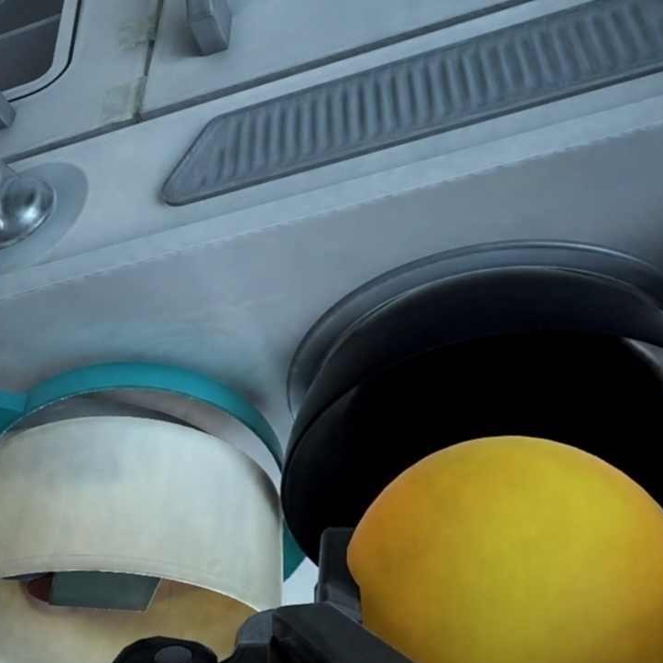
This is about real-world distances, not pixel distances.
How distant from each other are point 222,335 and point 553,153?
13.2cm

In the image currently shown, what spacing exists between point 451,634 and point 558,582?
1.7 centimetres

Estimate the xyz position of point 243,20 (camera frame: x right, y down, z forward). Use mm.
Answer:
(-38, -134, 360)

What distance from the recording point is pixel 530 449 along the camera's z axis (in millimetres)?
138

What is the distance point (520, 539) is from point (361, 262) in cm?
16.5

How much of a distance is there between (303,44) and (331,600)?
0.841 feet

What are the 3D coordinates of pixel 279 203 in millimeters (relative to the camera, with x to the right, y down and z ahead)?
(-17, -41, 268)

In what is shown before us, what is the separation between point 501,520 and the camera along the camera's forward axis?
0.124m

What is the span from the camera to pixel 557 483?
12.9cm

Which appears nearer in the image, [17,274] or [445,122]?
[445,122]

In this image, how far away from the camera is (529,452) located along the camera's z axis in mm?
137

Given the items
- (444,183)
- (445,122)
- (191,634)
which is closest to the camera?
(444,183)

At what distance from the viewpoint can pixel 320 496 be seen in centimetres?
32.8

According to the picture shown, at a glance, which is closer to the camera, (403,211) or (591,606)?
(591,606)

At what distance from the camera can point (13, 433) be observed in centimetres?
33.0

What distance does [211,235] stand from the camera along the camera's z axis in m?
0.270

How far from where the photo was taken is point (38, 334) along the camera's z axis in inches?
11.88

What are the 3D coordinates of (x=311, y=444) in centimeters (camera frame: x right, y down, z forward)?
(-0.7, 4.1, 30.4)

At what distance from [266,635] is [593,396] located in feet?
0.834

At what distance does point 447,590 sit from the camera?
0.397 ft

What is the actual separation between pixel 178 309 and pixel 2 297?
6.0 cm

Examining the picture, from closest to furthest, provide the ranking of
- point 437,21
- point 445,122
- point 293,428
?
point 445,122
point 293,428
point 437,21

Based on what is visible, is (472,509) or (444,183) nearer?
(472,509)
